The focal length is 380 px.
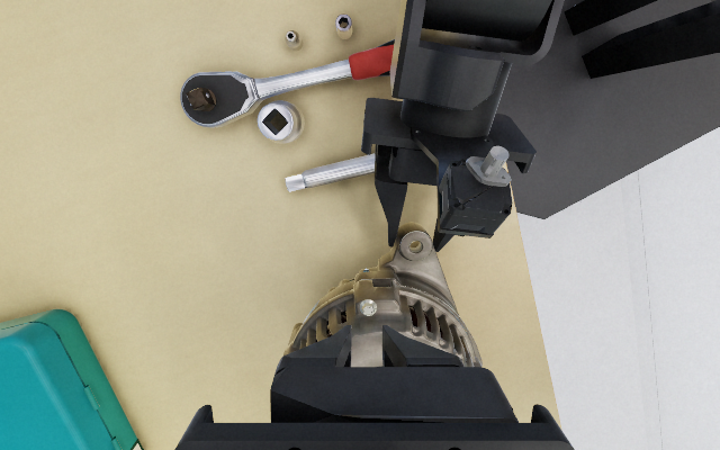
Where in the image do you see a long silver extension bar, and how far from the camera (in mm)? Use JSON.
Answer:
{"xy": [312, 177], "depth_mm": 309}

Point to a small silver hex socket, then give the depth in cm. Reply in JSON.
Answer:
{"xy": [343, 17], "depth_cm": 27.1}

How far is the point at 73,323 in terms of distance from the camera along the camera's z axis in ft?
1.147

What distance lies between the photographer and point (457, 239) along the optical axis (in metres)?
0.340

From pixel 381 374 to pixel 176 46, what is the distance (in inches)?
11.91

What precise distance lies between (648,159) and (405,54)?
2.873ft

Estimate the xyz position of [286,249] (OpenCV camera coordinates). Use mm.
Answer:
(-67, 22, 341)

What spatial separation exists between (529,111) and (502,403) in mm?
812

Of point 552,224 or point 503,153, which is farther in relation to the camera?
point 552,224

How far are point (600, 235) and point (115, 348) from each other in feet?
3.977

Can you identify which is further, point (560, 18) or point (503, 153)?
point (560, 18)

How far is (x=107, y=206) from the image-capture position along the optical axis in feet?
1.084

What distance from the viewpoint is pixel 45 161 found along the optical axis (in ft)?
1.051

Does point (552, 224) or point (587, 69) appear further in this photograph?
point (552, 224)

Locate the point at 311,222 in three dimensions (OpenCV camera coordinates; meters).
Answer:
(-0.044, -0.003, 0.335)

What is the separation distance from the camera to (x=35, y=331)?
317 mm

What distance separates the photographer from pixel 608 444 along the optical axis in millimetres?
1306

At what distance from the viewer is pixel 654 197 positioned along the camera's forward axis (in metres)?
1.085

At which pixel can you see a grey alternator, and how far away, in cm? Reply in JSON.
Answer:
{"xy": [428, 279], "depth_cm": 28.6}

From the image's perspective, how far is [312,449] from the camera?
0.308ft
